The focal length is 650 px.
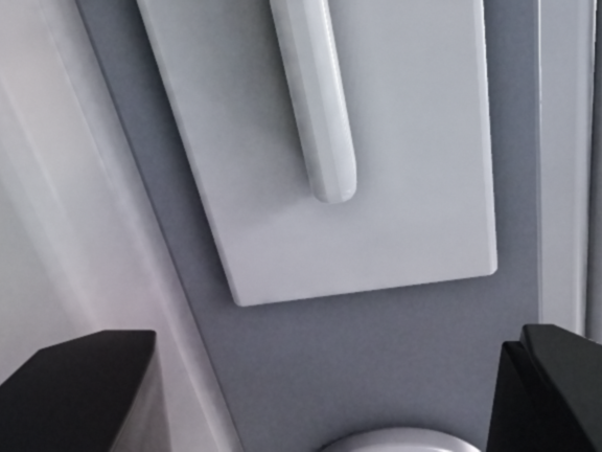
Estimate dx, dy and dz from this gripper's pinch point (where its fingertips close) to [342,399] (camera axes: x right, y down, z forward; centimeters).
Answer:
(0.5, 1.8, 5.9)

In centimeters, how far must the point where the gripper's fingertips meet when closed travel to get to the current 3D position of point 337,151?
3.1

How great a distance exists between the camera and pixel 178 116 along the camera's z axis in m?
0.100

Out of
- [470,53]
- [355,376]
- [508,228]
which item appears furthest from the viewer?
[355,376]

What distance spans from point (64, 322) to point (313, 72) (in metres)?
0.061

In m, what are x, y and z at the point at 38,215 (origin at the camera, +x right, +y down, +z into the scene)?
(-0.040, -0.002, 0.100)

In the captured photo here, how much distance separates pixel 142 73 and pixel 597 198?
0.079m

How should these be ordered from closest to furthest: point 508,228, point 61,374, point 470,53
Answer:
point 61,374 → point 470,53 → point 508,228

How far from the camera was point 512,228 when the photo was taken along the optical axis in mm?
113

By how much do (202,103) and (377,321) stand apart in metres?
0.054

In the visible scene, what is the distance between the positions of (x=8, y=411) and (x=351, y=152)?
56mm

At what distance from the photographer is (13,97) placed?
0.308ft

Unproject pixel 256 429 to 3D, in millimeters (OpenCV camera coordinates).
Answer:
(-10, 45, 144)

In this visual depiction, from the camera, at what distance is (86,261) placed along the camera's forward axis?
0.109m

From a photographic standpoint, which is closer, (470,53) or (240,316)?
(470,53)

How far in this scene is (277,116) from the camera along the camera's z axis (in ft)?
0.326

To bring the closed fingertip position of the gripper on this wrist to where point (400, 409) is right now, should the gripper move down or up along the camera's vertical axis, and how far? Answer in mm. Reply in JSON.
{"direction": "down", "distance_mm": 21}

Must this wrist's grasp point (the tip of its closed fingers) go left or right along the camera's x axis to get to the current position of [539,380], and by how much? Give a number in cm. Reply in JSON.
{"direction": "right", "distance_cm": 2.0}

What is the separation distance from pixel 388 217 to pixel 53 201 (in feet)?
0.175

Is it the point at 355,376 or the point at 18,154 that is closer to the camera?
the point at 18,154

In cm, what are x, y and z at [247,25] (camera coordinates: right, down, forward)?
(-0.8, -2.8, 9.2)

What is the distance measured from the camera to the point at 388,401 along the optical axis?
0.449ft

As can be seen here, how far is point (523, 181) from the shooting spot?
108mm

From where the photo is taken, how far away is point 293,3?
8.0 centimetres

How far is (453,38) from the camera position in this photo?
0.301ft

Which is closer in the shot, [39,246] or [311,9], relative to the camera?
[311,9]
